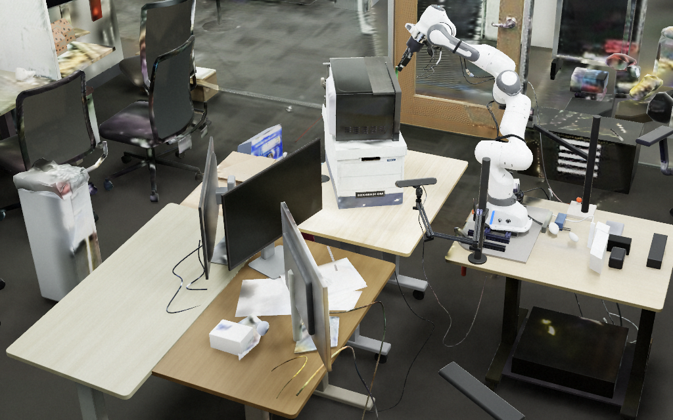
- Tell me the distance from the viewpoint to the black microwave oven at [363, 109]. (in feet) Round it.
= 13
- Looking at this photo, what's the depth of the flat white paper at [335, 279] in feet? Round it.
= 13
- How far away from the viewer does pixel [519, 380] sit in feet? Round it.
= 14
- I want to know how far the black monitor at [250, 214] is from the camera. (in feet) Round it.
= 12
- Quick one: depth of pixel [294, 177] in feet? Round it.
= 13
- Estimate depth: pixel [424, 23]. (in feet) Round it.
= 14
